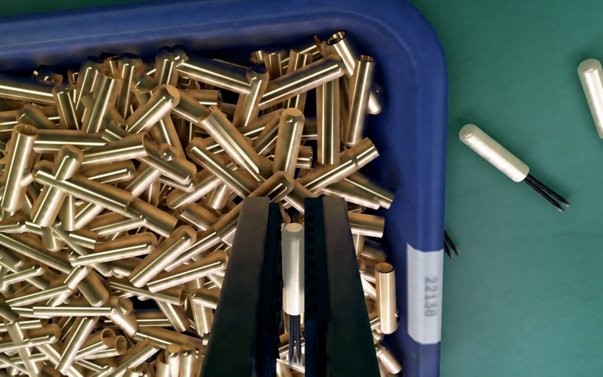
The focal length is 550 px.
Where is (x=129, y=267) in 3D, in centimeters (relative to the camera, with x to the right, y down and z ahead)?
(-4.7, 2.2, 15.0)

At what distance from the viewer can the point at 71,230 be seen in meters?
0.143

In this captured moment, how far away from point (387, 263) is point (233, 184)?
0.053m

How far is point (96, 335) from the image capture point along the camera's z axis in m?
0.162

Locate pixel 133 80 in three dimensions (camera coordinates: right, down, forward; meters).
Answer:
(-0.039, -0.025, 0.127)

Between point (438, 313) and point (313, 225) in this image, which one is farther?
point (438, 313)

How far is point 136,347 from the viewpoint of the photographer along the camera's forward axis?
0.166m

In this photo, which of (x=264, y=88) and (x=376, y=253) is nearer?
(x=264, y=88)

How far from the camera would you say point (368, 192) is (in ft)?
0.479

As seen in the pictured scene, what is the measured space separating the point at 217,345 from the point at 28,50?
85 millimetres

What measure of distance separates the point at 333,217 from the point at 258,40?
0.051 meters

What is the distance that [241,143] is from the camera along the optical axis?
0.133 metres

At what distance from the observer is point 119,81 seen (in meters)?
0.127

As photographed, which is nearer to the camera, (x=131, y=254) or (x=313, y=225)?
(x=313, y=225)

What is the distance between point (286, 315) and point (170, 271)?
0.036 m

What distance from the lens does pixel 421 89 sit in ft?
0.419

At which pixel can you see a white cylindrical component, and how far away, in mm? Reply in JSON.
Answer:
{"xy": [493, 147], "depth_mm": 153}

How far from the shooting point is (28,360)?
0.164 meters
